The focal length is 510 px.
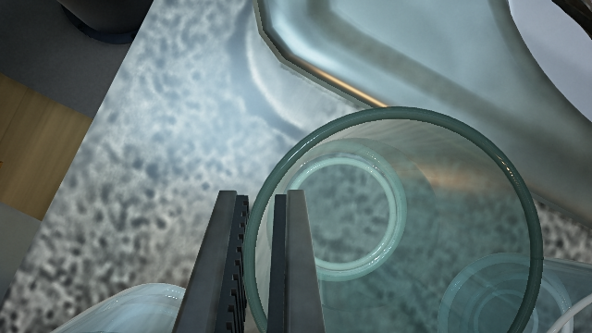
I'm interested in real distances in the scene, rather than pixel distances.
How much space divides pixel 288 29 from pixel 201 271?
4.74 inches

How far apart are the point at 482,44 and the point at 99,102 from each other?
91.1cm

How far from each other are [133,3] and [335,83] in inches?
30.06

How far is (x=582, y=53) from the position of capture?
0.359 m

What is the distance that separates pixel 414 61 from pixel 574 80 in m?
0.214

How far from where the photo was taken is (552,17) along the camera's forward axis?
1.160 feet

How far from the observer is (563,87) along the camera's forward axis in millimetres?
361

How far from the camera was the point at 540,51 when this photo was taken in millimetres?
357

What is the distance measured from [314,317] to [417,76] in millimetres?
136

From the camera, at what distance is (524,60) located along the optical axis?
0.699 ft

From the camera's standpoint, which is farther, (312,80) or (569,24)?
(569,24)

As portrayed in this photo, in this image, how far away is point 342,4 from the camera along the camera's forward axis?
0.205 m

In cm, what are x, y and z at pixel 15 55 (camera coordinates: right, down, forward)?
(-53.7, -21.3, 97.8)

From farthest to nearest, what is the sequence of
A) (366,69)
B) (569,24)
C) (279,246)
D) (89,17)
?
(89,17) > (569,24) > (366,69) > (279,246)

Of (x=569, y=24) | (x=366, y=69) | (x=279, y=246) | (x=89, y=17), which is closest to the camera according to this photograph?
(x=279, y=246)

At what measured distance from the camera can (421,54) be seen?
0.684 ft

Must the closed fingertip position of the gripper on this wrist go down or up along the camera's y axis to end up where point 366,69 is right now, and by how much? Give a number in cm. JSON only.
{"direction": "up", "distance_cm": 5.4}

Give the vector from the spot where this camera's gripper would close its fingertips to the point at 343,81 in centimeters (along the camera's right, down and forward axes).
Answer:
(2.8, -5.0, 6.7)

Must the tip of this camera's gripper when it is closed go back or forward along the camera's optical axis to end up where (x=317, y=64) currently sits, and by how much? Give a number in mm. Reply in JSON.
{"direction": "forward", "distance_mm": 66}

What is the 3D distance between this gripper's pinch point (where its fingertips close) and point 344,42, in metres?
0.098

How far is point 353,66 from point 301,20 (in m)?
0.027

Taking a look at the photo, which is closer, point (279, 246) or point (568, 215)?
point (279, 246)

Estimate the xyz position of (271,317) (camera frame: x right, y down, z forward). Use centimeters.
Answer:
(-0.5, 2.9, 9.7)

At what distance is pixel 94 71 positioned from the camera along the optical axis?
992mm

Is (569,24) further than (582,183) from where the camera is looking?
Yes

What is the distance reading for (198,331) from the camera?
0.306ft

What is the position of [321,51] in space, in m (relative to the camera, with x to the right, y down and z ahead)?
(0.010, -0.045, 0.200)
